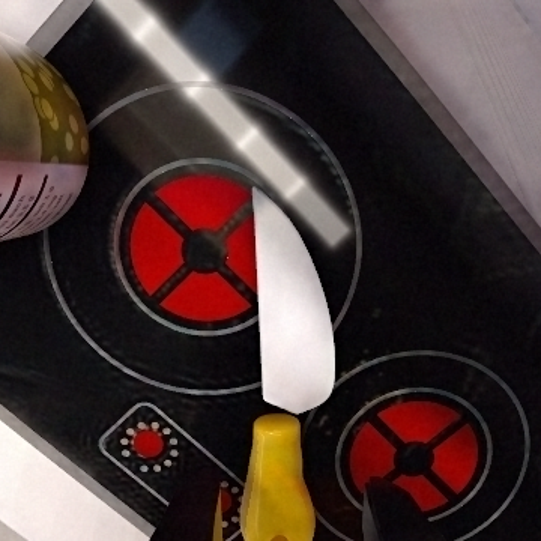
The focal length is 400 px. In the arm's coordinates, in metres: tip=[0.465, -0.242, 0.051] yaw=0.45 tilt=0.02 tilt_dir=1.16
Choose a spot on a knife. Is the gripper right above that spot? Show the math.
Knife: at (295, 340)
Spot straight below the gripper: (291, 470)
Offset right in the picture ≈ 0.002 m
Offset up in the picture ≈ 0.045 m
Picture right, in the arm's axes = (cos(yaw), sin(yaw)) = (cos(0.45), sin(0.45)) = (0.900, 0.435)
Picture up, in the arm's axes = (-sin(yaw), cos(yaw)) = (-0.435, 0.900)
Move = offset right · picture right + offset up · picture up = 0.002 · (0.900, 0.435) + 0.045 · (-0.435, 0.900) = (-0.018, 0.041) m
Goal = tip + move = (0.465, -0.242) + (-0.018, 0.041) = (0.447, -0.201) m
Length of the move = √((-0.018)² + 0.041²) = 0.045 m
Lined up (within 0.02 m)? 0.045 ≥ 0.02, so no
